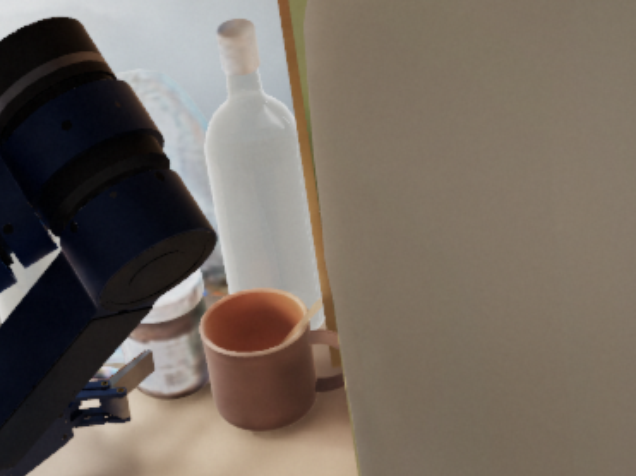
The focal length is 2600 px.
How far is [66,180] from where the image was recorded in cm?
154.1

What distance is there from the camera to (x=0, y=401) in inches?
64.09

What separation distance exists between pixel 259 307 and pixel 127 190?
0.773 meters

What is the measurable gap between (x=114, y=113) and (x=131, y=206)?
62mm

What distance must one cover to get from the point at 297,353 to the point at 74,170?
720mm

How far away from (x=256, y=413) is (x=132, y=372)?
114mm

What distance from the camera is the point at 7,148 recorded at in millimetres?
1562

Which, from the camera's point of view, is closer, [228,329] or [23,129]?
[23,129]

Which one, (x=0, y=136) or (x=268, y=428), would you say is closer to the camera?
(x=0, y=136)

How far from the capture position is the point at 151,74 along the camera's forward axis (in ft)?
7.770

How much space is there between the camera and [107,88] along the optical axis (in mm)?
1561

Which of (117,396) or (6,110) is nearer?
(6,110)

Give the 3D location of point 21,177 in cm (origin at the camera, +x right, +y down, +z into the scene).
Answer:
(-17.8, -3.7, 155.6)

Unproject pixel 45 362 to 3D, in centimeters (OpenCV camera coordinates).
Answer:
(-16.7, 7.6, 159.5)

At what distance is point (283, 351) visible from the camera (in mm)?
2220

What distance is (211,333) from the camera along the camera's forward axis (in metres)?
2.276

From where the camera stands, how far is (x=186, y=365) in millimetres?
2302

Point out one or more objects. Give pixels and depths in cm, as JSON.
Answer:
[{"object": "brown mug", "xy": [263, 372], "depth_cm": 222.5}]
